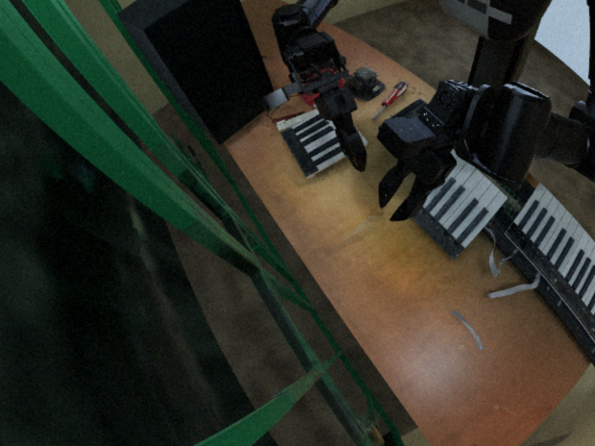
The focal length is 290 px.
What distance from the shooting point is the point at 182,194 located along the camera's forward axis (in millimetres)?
333

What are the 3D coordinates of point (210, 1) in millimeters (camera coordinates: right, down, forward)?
(-191, -482, 491)

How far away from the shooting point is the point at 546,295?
0.46m

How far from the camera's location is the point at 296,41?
0.47 m

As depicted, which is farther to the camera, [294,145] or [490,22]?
[294,145]

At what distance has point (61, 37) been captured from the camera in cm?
19.8

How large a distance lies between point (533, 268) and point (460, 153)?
0.36 m

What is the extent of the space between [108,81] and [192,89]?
0.39 meters

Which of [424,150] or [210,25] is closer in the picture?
[424,150]

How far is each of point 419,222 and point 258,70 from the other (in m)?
0.57

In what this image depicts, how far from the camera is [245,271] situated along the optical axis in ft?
1.72

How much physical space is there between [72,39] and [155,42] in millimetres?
335

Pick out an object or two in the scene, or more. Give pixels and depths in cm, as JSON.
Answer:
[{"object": "green metal grille", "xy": [119, 160], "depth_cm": 20.9}, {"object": "tall black box", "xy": [191, 45], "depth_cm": 54.7}, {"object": "piano key block", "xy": [548, 239], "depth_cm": 47.0}]

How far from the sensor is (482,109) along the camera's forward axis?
315 mm

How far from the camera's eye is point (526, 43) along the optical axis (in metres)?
0.52

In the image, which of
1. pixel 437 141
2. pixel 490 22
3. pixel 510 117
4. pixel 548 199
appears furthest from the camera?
pixel 548 199

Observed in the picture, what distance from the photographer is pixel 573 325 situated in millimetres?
405

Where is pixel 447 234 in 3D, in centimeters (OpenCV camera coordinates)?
(32.1, 2.6, 57.2)
